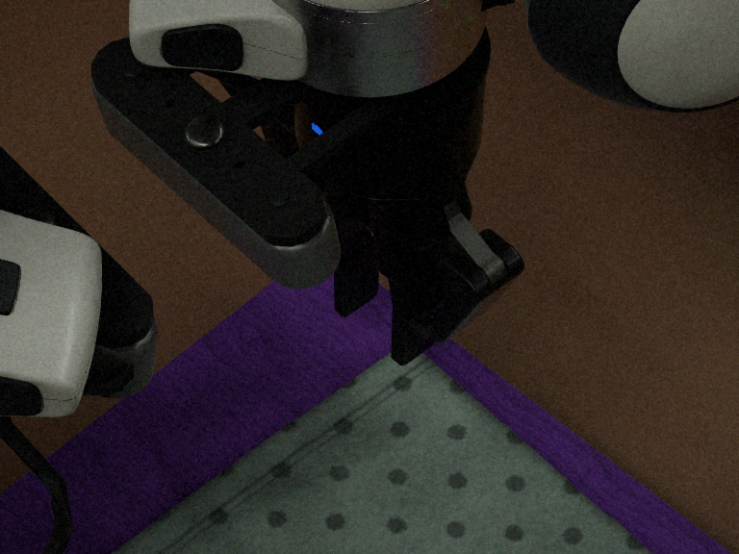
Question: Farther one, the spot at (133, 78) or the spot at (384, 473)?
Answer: the spot at (384, 473)

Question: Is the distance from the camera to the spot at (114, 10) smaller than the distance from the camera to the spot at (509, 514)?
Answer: no

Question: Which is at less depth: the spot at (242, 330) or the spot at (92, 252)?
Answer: the spot at (92, 252)

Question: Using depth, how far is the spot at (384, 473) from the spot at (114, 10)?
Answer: ~40.5 cm

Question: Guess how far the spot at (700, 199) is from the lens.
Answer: ~123.8 cm

